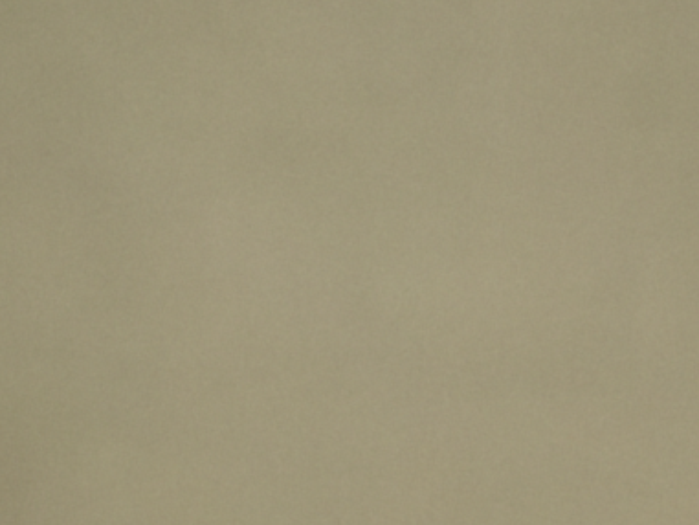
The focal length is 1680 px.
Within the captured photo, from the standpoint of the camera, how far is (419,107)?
17.1cm

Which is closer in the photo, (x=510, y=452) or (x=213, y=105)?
(x=213, y=105)

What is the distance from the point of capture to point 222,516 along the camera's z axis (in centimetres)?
21.9

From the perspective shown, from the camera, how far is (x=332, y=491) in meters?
0.212

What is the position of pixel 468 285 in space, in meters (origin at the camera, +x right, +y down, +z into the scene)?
(0.013, 0.003, 0.186)

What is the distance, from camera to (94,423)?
0.692 ft

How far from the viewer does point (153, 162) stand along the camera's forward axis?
18.1cm

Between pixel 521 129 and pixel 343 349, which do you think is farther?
pixel 343 349

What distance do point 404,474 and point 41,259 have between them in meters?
0.051

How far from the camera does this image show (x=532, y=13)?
16.1 cm

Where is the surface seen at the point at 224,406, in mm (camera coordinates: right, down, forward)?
(-15, 17, 205)

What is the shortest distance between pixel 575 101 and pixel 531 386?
0.134 ft

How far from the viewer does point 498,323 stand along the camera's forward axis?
18.9cm

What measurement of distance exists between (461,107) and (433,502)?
0.061m

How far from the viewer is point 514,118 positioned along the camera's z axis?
0.557 feet

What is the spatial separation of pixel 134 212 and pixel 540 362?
0.049 metres

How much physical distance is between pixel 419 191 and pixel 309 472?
0.048 m

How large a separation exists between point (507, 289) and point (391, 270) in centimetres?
1.3

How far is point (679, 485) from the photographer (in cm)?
20.1

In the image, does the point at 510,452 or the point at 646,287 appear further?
the point at 510,452

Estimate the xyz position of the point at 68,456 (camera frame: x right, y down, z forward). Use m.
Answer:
(-0.035, 0.024, 0.216)
